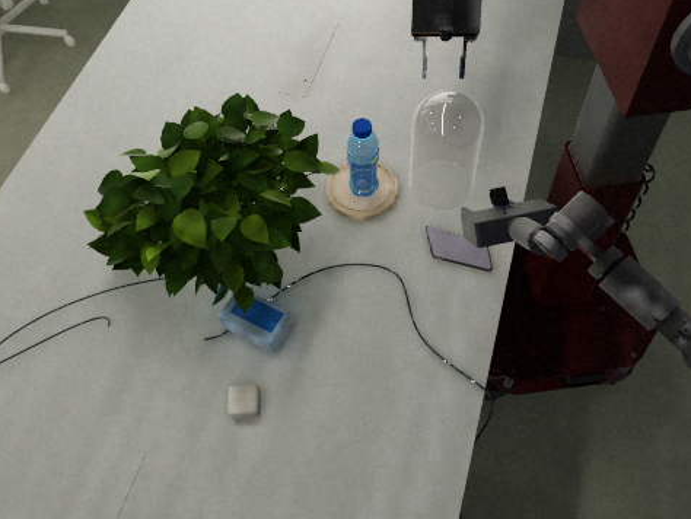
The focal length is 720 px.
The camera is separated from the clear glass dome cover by 4.9 feet.
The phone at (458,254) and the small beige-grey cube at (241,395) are 1.8 feet apart.
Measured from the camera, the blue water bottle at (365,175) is 5.1 feet away.
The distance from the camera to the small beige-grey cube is 4.5 feet.
